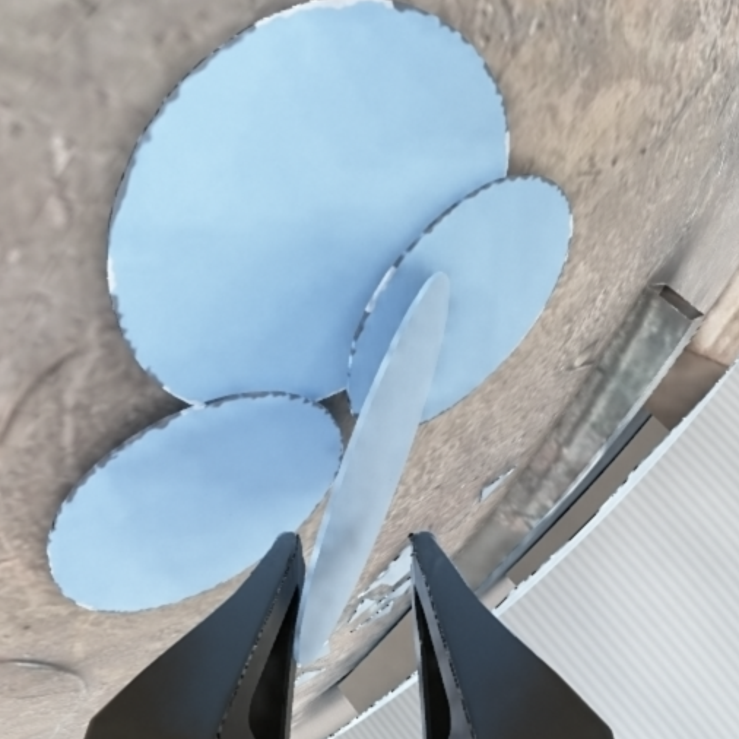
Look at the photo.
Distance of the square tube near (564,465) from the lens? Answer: The camera is 39.6 centimetres from the square tube near (564,465).
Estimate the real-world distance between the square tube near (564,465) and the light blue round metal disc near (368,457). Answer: Approximately 34.4 centimetres.
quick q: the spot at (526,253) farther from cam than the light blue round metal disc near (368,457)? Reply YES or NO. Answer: YES
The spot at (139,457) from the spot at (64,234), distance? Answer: About 6.5 centimetres.
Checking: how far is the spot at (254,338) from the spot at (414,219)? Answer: approx 5.4 centimetres
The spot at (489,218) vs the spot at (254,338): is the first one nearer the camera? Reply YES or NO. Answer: NO
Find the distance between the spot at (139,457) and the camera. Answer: 11.9 centimetres or so.
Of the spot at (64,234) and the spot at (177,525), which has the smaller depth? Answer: The spot at (64,234) is in front.
